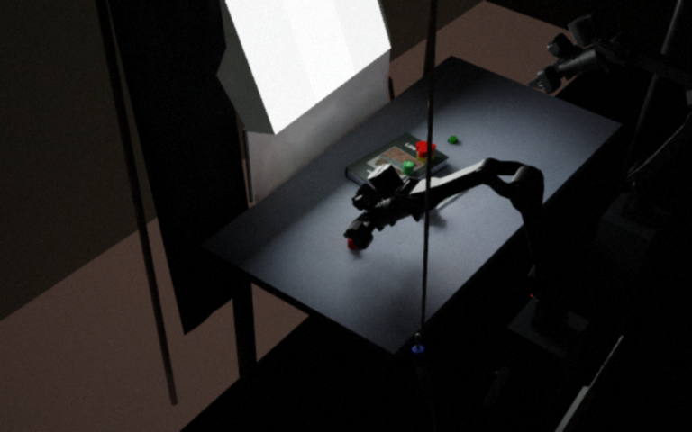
Kindly provide the distance between point column 458, row 280 and point column 249, row 218.
1) 0.56 m 2) 0.95 m

1

distance camera point column 117, row 73
1) 0.83 m 2) 0.18 m 3) 1.75 m 4) 0.39 m

3

Which is nearest the camera out of point column 459, row 381 and point column 487, row 233?
1) point column 487, row 233 2) point column 459, row 381

1

If you stretched a string from point column 391, row 333 straight to point column 117, row 73, how long would it be?
1) 0.83 m 2) 0.48 m

1

